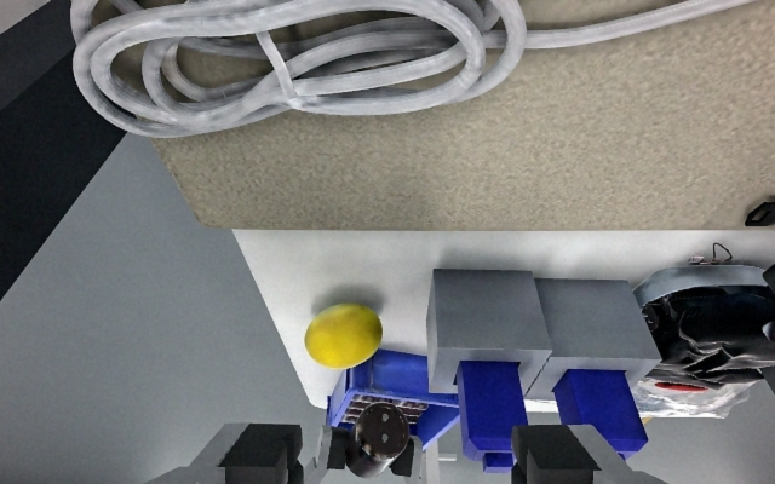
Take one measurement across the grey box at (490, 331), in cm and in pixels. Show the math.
Physical size ~ 10.8 cm
Opposite edges: (426, 330), (547, 333)
Apparent size = sqrt((547 - 426)**2 + (333 - 330)**2) = 121 px
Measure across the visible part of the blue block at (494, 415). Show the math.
Physical size ~ 5.3 cm
Opposite edges: (460, 419), (526, 413)
Apparent size = sqrt((526 - 460)**2 + (419 - 413)**2) = 66 px
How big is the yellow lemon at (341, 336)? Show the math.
Physical size ~ 7.6 cm
Opposite edges: (308, 353), (378, 318)
Apparent size = sqrt((378 - 308)**2 + (353 - 318)**2) = 78 px
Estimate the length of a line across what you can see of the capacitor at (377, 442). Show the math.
Physical size ~ 2.6 cm
Opposite edges: (356, 421), (394, 459)
Apparent size = sqrt((394 - 356)**2 + (459 - 421)**2) = 54 px
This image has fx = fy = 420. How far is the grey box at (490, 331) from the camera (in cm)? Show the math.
Depth = focal length * physical size / apparent size = 420 * 10.8 / 121 = 37.5 cm
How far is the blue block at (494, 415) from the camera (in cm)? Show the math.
Depth = focal length * physical size / apparent size = 420 * 5.3 / 66 = 33.7 cm
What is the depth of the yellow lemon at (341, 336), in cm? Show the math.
Depth = focal length * physical size / apparent size = 420 * 7.6 / 78 = 40.9 cm
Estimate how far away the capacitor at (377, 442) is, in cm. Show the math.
Depth = focal length * physical size / apparent size = 420 * 2.6 / 54 = 20.2 cm
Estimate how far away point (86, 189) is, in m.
1.350
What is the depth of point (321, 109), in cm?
18.8
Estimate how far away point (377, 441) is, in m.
0.206
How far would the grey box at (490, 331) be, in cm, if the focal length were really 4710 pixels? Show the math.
Depth = focal length * physical size / apparent size = 4710 * 10.8 / 121 = 420.4 cm
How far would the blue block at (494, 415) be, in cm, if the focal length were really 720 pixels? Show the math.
Depth = focal length * physical size / apparent size = 720 * 5.3 / 66 = 57.8 cm
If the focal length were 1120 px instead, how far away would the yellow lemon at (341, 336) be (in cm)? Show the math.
Depth = focal length * physical size / apparent size = 1120 * 7.6 / 78 = 109.1 cm
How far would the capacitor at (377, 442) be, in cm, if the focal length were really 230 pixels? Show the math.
Depth = focal length * physical size / apparent size = 230 * 2.6 / 54 = 11.1 cm
